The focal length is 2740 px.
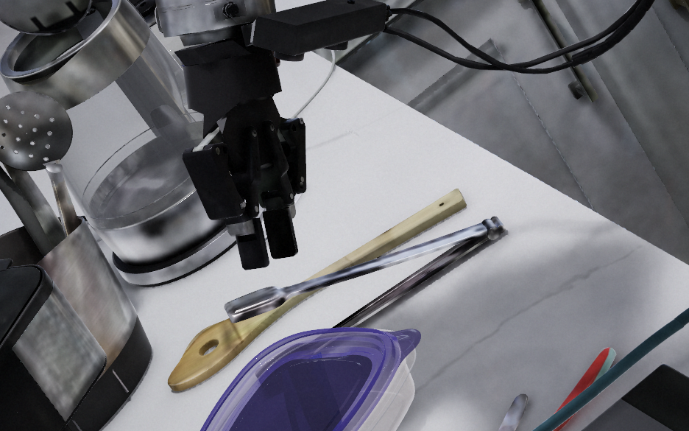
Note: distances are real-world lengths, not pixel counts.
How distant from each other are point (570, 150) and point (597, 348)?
35.64 inches

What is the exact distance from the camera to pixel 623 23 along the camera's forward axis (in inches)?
82.05

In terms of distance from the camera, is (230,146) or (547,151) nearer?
(230,146)

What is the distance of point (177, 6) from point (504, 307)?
0.368m

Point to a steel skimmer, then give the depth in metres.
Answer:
[43,124], 2.402 metres

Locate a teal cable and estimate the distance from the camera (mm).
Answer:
[660,334], 1975 mm

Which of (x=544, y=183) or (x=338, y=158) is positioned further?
(x=338, y=158)

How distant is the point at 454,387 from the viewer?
6.959ft

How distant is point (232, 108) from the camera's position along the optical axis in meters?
2.043

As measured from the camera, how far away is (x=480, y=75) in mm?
2884

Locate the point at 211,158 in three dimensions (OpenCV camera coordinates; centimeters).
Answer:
(-9.7, -4.2, 201.1)

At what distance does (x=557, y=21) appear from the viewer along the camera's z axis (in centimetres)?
290.1

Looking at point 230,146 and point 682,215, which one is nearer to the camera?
point 230,146

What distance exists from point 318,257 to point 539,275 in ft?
0.925

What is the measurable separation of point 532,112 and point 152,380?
0.698 meters

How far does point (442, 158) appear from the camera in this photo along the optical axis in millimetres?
2429

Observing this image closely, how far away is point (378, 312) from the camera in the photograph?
2272 millimetres

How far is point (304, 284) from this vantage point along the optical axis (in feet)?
7.384

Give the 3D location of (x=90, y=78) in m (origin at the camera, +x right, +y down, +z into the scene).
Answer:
(-0.223, -0.121, 2.418)

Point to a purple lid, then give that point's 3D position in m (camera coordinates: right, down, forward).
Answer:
(321, 377), at (-0.018, 0.126, 2.140)
